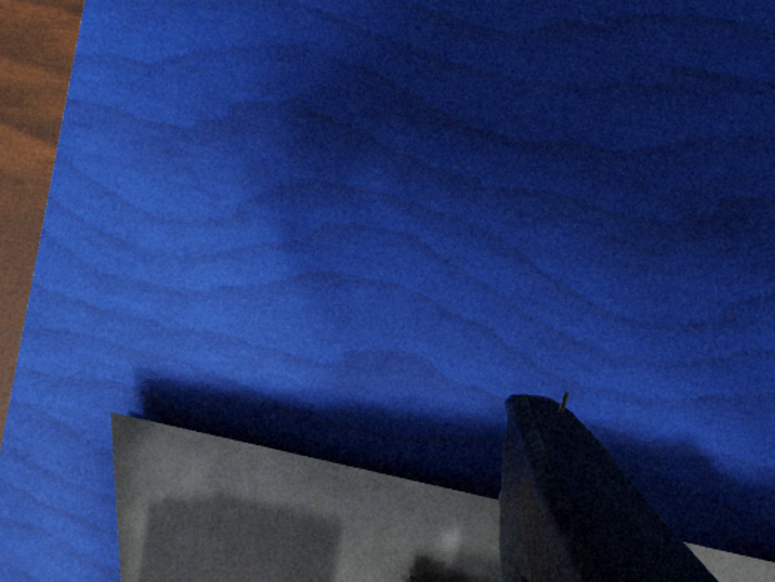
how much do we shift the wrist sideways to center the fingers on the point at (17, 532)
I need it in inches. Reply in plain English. Measured left/right from the fingertips, the point at (17, 532) sits 1.5 inches left.
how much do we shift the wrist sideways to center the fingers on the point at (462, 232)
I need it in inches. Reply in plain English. Measured left/right from the fingertips, the point at (462, 232) sits 0.9 inches right.
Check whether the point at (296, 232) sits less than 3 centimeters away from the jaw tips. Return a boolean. False
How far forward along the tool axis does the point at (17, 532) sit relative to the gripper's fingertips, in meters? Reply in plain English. Along where the gripper points, the separation between its tips and the point at (17, 532) is 0.039 meters.
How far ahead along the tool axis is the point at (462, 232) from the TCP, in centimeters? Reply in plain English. The fingertips would draw even with the point at (462, 232) after a forward move of 4.9 centimeters.
